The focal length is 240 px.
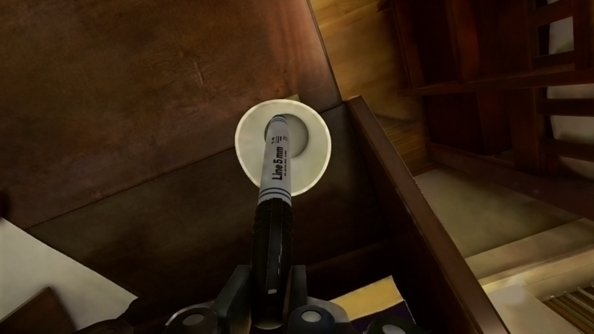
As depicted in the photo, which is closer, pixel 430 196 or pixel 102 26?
pixel 102 26

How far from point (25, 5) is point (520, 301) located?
945 mm

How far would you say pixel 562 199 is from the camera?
1.941 ft

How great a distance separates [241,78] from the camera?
0.31 meters

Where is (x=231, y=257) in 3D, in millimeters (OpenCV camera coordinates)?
(-104, 143, 376)

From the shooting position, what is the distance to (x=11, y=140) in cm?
32.7

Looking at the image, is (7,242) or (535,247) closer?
(7,242)

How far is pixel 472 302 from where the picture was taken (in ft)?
0.59

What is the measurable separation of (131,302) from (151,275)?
66mm

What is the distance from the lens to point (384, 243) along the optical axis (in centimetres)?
37.1

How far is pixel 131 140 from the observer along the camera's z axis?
32.9 cm

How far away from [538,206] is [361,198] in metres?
0.74

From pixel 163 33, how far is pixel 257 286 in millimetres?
337

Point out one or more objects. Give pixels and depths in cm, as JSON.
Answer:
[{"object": "pen", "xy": [272, 174], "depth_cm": 13.2}]

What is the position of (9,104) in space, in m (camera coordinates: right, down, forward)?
(-0.384, -0.084, 0.317)

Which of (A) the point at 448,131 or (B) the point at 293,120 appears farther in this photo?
(A) the point at 448,131

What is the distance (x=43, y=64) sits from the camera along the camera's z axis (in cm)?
30.6

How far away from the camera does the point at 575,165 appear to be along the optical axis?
1.895 feet
